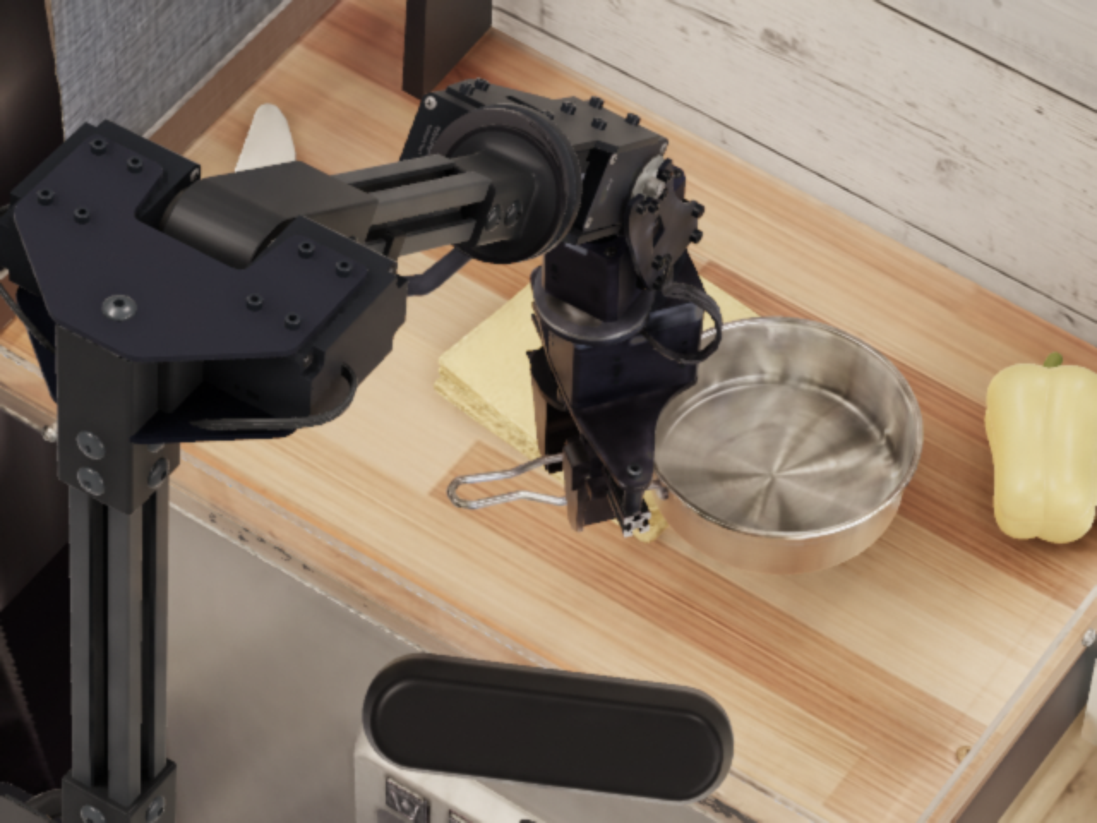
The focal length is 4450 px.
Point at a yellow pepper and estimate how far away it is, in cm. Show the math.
Position in the image: (1020, 420)
Opposite edges: (1041, 365), (1041, 537)
Size in pixels = 537 − 365 = 172 px
Real size ≈ 6.2 cm
Distance = focal length × real size ÷ size in pixels = 4450 × 6.2 ÷ 172 = 160.4 cm
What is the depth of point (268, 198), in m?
1.20
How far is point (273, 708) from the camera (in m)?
1.75
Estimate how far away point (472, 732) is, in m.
1.10
